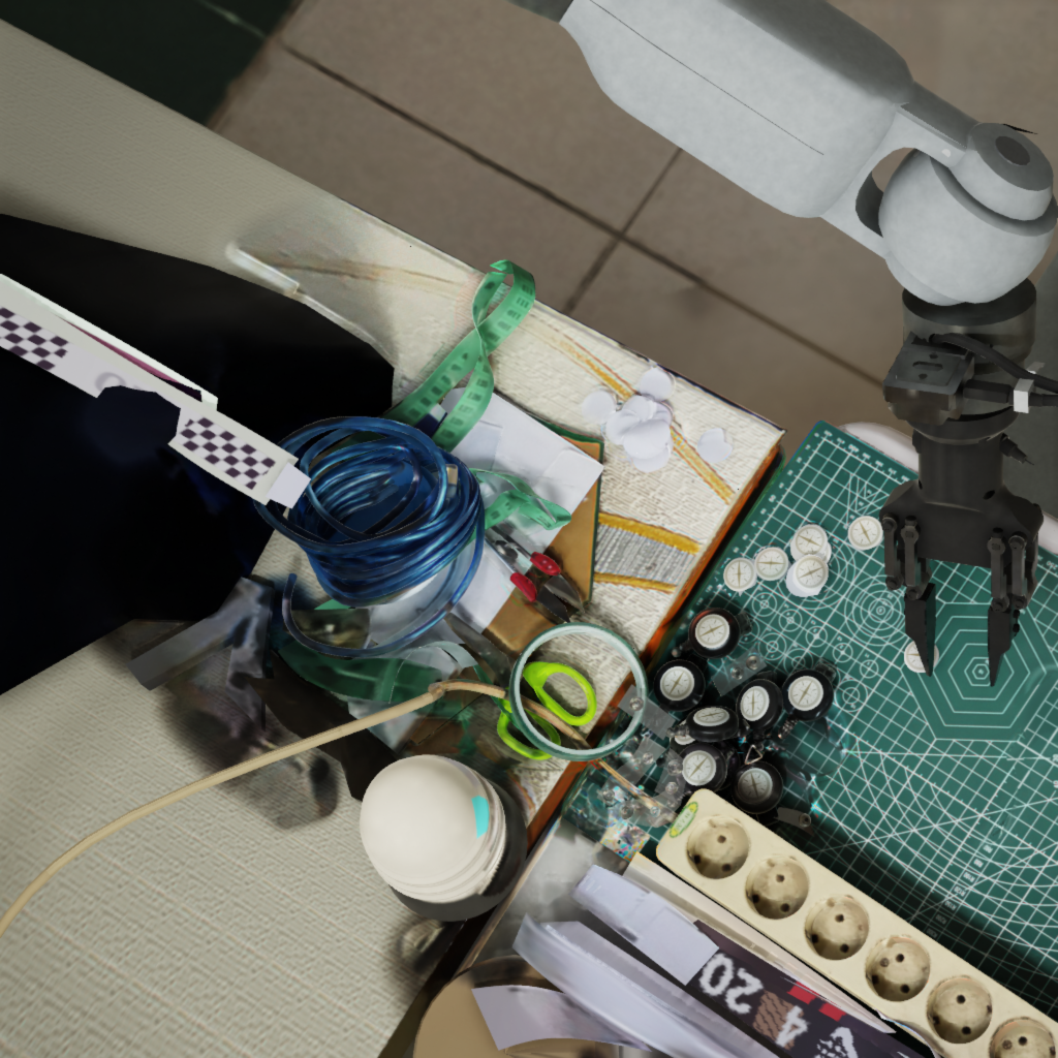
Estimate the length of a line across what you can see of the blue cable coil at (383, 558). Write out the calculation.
Real size: about 15.1 cm
Opposite edges: (346, 416), (406, 645)
Apparent size = sqrt((406 - 346)^2 + (645 - 416)^2) = 237 px
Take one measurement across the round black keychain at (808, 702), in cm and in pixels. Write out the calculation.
Real size: about 3.0 cm
Opposite edges: (783, 699), (831, 705)
Apparent size = sqrt((831 - 783)^2 + (705 - 699)^2) = 48 px
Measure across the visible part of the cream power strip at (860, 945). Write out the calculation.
Real size: about 5.4 cm
Opposite edges: (836, 983), (886, 908)
Apparent size = sqrt((886 - 836)^2 + (983 - 908)^2) = 90 px
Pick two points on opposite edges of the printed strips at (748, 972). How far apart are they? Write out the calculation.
Real size: about 5.0 cm
Opposite edges: (725, 1007), (770, 940)
Apparent size = sqrt((770 - 725)^2 + (1007 - 940)^2) = 81 px
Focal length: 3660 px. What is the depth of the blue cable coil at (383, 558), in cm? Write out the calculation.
Distance = focal length * real size / apparent size = 3660 * 15.1 / 237 = 233.2 cm
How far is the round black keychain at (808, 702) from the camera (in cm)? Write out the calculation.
Distance = focal length * real size / apparent size = 3660 * 3.0 / 48 = 228.8 cm
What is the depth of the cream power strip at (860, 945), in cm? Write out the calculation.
Distance = focal length * real size / apparent size = 3660 * 5.4 / 90 = 219.6 cm
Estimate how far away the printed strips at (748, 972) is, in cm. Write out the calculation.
Distance = focal length * real size / apparent size = 3660 * 5.0 / 81 = 225.9 cm
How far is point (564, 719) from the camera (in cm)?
227.1
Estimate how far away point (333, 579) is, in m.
2.312
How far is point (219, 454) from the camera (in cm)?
231.1
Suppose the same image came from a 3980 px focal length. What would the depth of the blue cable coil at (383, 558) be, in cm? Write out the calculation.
Distance = focal length * real size / apparent size = 3980 * 15.1 / 237 = 253.6 cm
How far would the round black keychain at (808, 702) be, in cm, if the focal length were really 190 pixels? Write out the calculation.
Distance = focal length * real size / apparent size = 190 * 3.0 / 48 = 11.9 cm
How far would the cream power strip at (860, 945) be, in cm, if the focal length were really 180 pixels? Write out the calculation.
Distance = focal length * real size / apparent size = 180 * 5.4 / 90 = 10.8 cm
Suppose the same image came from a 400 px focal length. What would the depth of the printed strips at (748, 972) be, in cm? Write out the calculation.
Distance = focal length * real size / apparent size = 400 * 5.0 / 81 = 24.7 cm
